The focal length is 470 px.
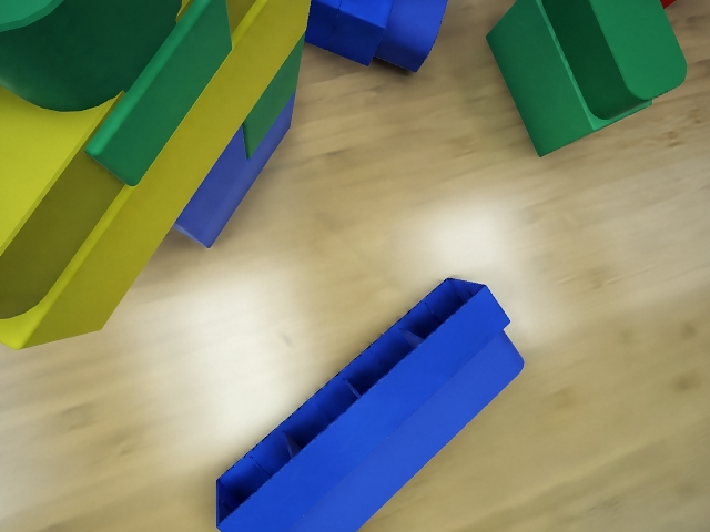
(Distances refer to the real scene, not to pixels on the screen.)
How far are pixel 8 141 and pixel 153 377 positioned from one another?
144mm

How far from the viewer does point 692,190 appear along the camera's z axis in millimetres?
238

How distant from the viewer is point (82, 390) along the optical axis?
0.178m

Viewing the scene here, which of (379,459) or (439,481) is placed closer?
(379,459)

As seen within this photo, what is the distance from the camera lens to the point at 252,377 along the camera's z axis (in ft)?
0.626

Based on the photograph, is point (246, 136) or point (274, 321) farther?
point (274, 321)

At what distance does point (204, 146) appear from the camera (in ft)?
0.335

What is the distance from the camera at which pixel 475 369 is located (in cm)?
17.9

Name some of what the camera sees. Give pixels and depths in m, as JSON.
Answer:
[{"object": "green block", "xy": [621, 50], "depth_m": 0.165}, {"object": "blue block", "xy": [276, 486], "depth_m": 0.158}]

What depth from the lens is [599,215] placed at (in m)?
0.226

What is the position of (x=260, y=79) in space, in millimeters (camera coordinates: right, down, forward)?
(-23, -45, 112)

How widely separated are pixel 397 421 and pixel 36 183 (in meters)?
0.141

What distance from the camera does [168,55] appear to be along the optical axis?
0.063 m

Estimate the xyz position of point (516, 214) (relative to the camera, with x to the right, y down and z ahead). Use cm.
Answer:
(7.6, -2.4, 21.8)

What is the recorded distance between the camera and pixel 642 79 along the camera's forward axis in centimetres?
16.6

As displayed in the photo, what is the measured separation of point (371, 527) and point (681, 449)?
158mm

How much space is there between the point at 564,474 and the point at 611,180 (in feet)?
0.468

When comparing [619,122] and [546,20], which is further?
[619,122]
